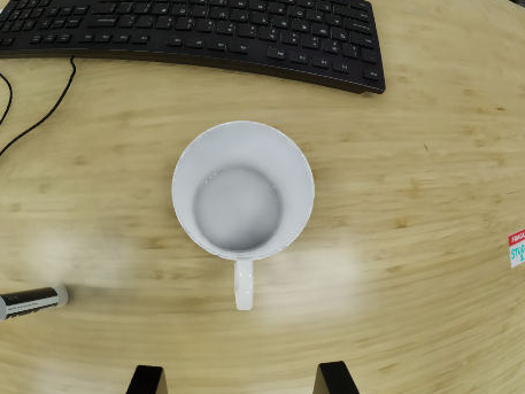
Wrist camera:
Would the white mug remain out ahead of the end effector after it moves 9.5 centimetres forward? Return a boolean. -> True
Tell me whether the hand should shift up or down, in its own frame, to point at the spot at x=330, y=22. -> up
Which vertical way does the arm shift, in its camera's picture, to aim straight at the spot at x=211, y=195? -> up
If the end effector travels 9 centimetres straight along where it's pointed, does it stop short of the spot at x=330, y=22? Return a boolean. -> True
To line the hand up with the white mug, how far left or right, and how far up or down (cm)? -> left 0.5; up 3.2
